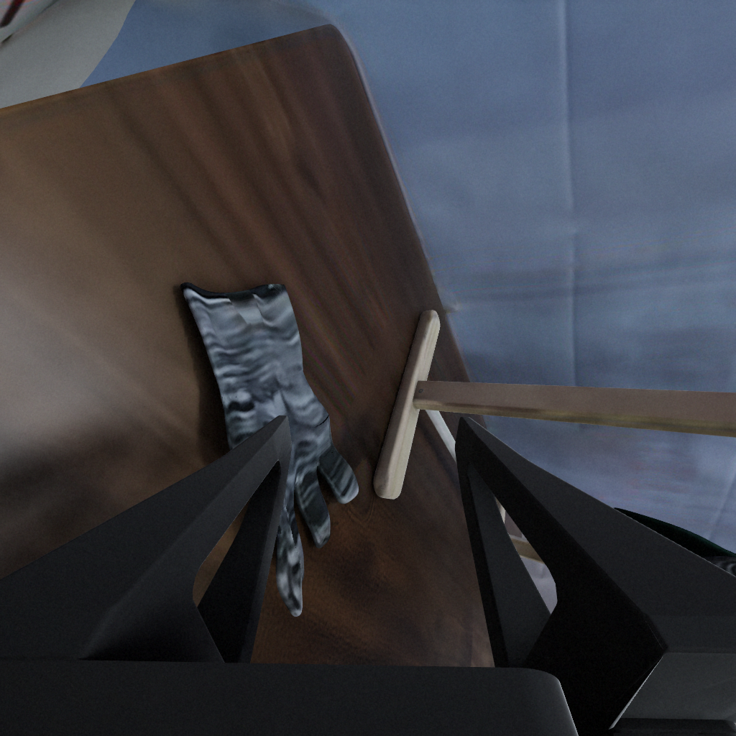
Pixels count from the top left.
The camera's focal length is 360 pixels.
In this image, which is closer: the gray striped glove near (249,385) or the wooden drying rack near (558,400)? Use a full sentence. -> Of the gray striped glove near (249,385) and the wooden drying rack near (558,400), nearest the camera position is the gray striped glove.
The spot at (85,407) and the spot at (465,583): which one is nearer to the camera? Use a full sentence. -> Weighing the spot at (85,407) against the spot at (465,583) for camera distance, the nearer is the spot at (85,407).
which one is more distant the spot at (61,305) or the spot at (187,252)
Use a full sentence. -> Between the spot at (61,305) and the spot at (187,252), the greater distance from the camera belongs to the spot at (187,252).
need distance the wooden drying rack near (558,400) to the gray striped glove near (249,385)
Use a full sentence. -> The direct distance between the wooden drying rack near (558,400) and the gray striped glove near (249,385) works out to 23.8 cm.
